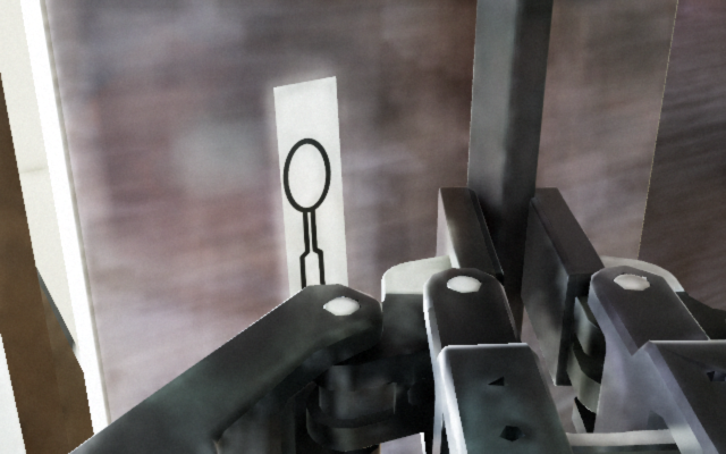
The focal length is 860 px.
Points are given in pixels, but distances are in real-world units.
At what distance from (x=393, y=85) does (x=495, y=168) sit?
0.034m

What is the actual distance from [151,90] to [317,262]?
52 millimetres

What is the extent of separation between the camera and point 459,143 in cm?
19.4

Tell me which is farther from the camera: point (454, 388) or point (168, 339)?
point (168, 339)

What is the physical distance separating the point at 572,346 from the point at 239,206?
71 mm

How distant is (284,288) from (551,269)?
6.3 centimetres

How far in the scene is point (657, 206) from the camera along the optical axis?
45.0cm

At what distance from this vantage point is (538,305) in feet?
0.510

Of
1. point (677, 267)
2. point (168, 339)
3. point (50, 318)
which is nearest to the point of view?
point (168, 339)

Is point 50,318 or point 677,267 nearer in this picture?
point 677,267

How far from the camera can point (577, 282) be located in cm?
13.5

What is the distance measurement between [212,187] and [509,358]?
0.271 ft

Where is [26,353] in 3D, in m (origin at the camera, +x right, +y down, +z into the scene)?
(-0.127, 0.048, 0.323)

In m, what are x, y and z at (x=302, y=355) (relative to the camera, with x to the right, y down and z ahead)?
(-0.008, 0.016, 0.110)

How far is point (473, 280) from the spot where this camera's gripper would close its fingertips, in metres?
0.047

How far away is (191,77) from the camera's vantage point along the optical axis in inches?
6.12

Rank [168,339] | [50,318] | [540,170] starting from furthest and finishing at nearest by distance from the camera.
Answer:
[50,318], [540,170], [168,339]

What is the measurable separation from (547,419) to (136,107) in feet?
0.312

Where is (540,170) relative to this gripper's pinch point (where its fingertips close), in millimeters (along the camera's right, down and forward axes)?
(17, -15, 39)

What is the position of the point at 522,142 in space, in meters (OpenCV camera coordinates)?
(0.029, -0.015, 0.155)

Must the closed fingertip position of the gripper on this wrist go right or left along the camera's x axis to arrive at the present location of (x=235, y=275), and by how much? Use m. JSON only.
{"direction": "left", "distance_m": 0.053}

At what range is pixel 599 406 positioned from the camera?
0.406 ft

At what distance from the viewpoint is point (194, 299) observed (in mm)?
174

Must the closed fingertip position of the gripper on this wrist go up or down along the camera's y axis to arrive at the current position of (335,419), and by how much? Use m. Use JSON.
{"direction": "down", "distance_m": 0.027}

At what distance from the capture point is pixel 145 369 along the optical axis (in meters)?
0.174

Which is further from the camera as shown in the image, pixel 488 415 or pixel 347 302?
pixel 347 302

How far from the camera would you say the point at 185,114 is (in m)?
0.158
